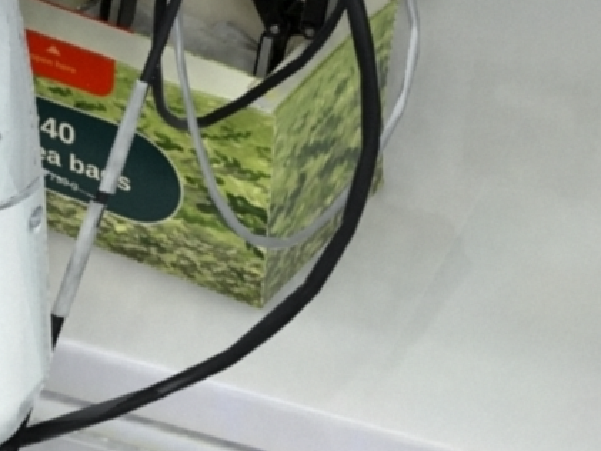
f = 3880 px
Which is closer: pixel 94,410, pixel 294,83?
Pixel 94,410
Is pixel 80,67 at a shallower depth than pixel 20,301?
No
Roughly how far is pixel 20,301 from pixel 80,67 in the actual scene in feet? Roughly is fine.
~2 feet
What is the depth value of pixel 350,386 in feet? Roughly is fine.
~6 feet
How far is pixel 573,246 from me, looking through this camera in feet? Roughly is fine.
~7 feet
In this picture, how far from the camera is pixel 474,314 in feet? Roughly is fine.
~6 feet
